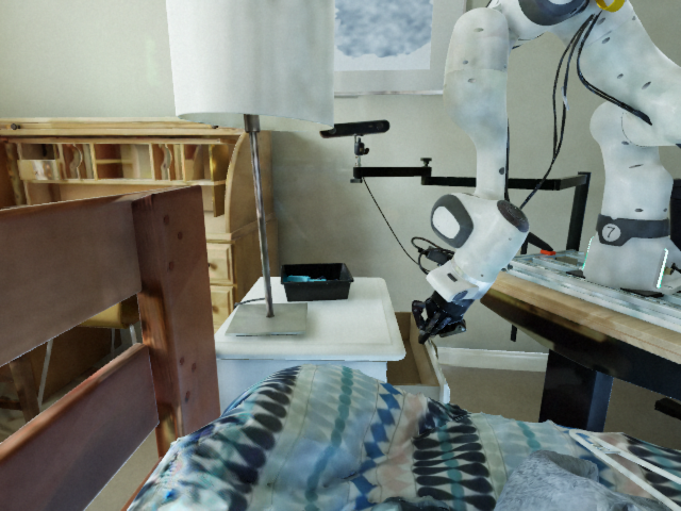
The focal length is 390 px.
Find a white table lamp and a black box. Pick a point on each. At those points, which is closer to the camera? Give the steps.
White table lamp: pixel (216, 77), depth ≈ 54.7 cm
Black box: pixel (328, 289), depth ≈ 90.8 cm
Depths: 54.7 < 90.8
Closer: white table lamp
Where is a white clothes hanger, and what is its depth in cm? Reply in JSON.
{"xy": [667, 503], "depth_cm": 38.0}
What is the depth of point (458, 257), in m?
0.737
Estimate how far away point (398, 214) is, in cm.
185.8
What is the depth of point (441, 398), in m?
0.740
